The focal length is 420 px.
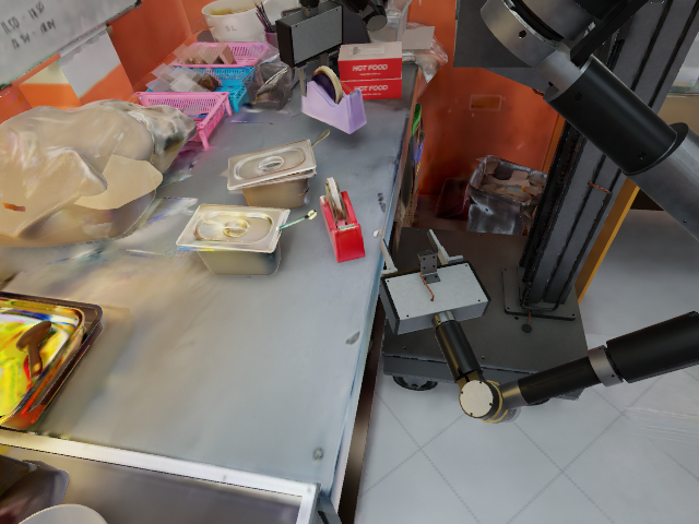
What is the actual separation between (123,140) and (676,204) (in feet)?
2.998

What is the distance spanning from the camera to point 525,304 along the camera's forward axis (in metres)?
1.210

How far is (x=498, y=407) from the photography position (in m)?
0.556

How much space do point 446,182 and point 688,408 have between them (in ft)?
4.157

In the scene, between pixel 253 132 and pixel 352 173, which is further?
pixel 253 132

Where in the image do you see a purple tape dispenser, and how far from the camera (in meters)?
(350, 107), 0.942 meters

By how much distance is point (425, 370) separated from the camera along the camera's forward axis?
1193 mm

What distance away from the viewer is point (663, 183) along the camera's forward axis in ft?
1.366

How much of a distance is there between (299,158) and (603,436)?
1259 millimetres

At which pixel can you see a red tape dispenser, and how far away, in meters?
[341, 236], 0.774 meters

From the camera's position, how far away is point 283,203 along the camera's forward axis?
91.0 cm

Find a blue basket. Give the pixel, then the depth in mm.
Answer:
(234, 96), 1218 mm

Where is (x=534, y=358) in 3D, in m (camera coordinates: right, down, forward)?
(0.486, 0.254, 1.110)

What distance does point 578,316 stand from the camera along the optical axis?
1.187 metres

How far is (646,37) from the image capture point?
0.665m

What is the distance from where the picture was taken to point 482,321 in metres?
1.199

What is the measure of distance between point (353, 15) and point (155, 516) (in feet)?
4.570

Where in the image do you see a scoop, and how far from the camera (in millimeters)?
[39,331], 677 millimeters

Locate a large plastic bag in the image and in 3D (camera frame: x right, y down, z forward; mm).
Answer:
[56,163], at (-555, -187, 800)

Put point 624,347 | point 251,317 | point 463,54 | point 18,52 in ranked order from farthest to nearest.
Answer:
1. point 18,52
2. point 251,317
3. point 463,54
4. point 624,347

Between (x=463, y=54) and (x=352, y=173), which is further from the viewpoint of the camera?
(x=352, y=173)

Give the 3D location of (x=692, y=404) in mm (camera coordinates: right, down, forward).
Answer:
(1110, 461, 1367)
